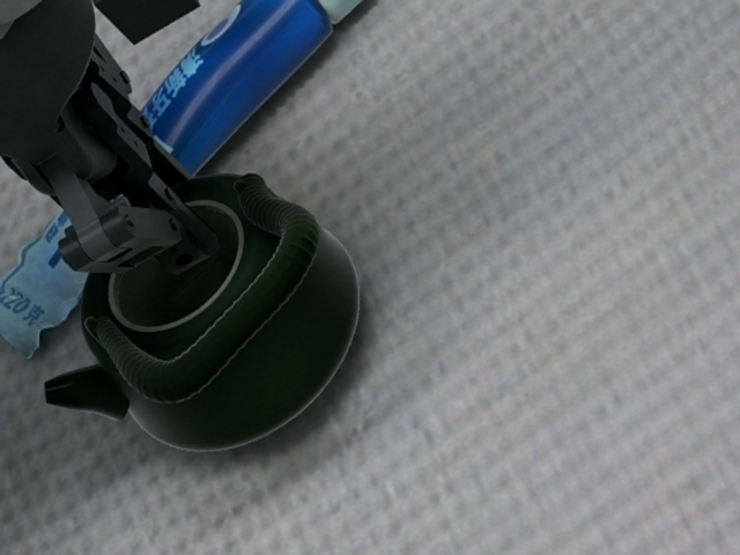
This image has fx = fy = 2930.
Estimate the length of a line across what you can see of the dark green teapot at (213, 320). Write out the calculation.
Physical size ≈ 10.2 cm
Edge pixels: (164, 443), (268, 187)
Size in the image = √((268 - 164)² + (443 - 187)²) = 276 px
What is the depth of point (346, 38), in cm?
116.1
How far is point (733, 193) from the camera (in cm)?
102.2
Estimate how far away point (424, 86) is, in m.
1.124
